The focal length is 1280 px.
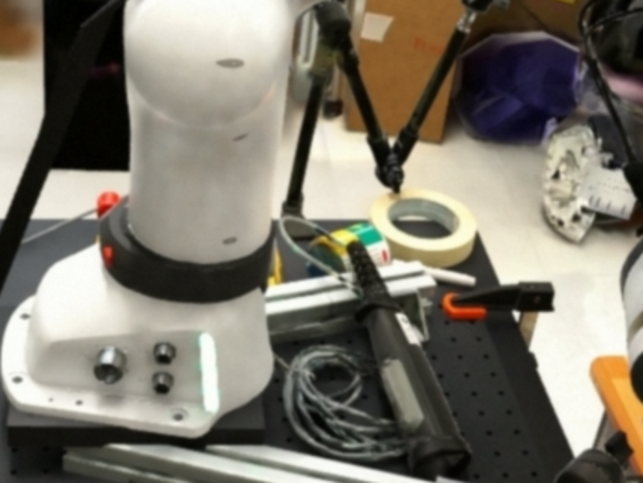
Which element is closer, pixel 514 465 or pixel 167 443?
pixel 167 443

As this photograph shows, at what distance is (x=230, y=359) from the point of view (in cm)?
99.4

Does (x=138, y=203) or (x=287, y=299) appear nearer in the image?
(x=138, y=203)

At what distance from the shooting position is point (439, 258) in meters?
1.32

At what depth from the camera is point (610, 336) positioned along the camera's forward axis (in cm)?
247.5

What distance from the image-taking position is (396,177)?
1.37 m

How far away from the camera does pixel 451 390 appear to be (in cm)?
115.9

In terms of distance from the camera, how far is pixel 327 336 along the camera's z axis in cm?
120.2

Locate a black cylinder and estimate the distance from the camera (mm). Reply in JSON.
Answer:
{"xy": [426, 449], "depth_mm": 1033}

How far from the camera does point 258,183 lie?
0.92 m

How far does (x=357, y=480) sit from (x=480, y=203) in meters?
1.86

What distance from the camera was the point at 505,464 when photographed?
1089mm

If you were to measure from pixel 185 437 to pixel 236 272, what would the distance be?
0.484 feet

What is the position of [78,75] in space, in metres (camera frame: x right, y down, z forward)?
(-0.155, -0.106, 0.817)

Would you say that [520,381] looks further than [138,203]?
Yes

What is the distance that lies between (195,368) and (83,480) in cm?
13.7

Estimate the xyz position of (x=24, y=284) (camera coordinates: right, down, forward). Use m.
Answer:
(-0.289, 0.041, 1.236)

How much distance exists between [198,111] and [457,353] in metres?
0.50
